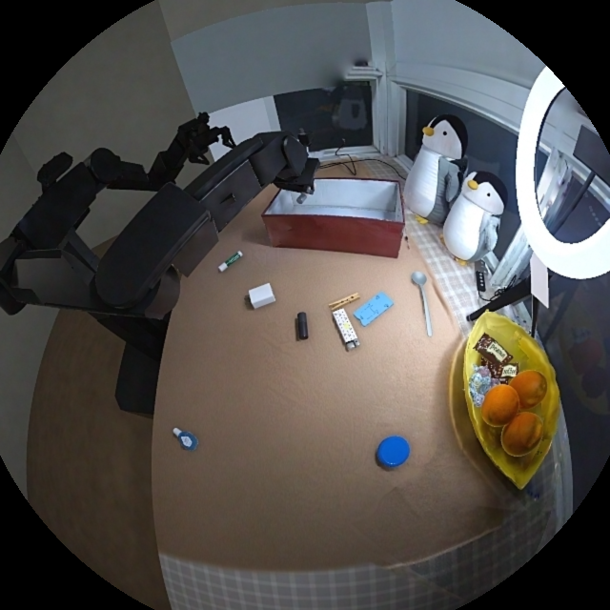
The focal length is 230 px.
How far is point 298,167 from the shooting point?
37.6cm

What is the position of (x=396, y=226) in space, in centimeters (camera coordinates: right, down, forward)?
(18.3, -15.8, 42.9)

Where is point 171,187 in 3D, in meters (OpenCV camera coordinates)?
(-0.167, -0.147, 0.234)

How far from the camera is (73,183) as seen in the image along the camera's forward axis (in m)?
0.308

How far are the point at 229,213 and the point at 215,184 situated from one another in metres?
0.052

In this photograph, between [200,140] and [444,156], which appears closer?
[444,156]

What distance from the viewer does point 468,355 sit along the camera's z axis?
332 millimetres

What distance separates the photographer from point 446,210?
500mm

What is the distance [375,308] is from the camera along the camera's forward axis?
0.436 metres

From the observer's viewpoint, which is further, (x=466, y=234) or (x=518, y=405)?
(x=466, y=234)

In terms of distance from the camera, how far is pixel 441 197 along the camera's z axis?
482 mm

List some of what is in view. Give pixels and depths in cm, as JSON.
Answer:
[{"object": "orange", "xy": [506, 400], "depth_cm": 23.9}, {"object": "small penguin plush", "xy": [482, 200], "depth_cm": 34.2}, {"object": "ring light", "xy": [555, 257], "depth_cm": 14.1}, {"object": "large penguin plush", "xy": [435, 168], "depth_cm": 44.4}]

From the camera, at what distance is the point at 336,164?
2.659ft

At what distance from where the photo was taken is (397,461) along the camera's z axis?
276mm

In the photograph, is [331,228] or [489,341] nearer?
[489,341]

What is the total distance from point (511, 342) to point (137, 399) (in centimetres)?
122.6

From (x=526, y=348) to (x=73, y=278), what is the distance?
2.447 ft

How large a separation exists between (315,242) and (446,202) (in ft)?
1.181
